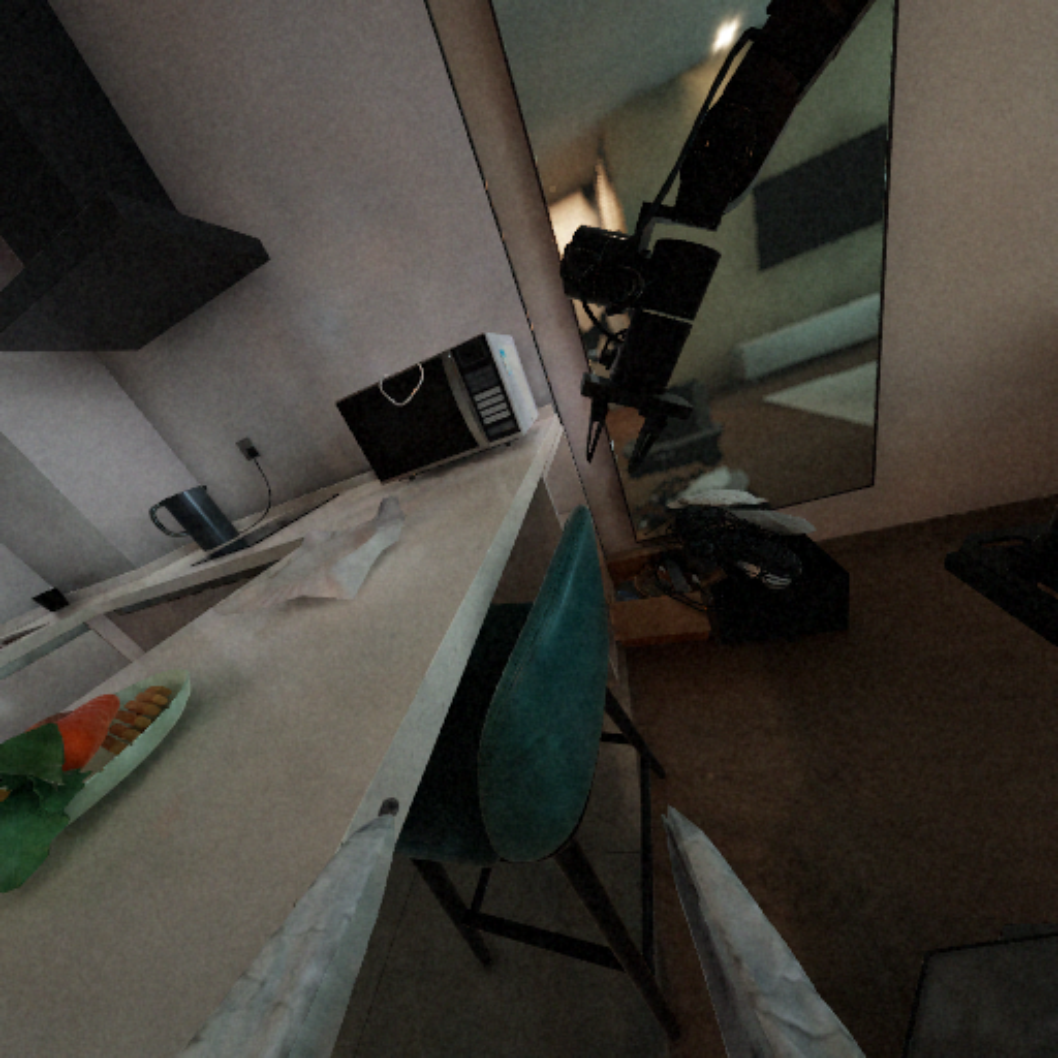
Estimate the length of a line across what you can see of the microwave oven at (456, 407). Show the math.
True size ~ 54.7 cm
Endpoints: (361, 452), (524, 376)
Apparent size = sqrt((524 - 361)**2 + (452 - 376)**2) = 180 px
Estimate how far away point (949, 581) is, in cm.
107.8
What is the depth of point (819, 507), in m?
1.293
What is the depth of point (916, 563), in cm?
117.7
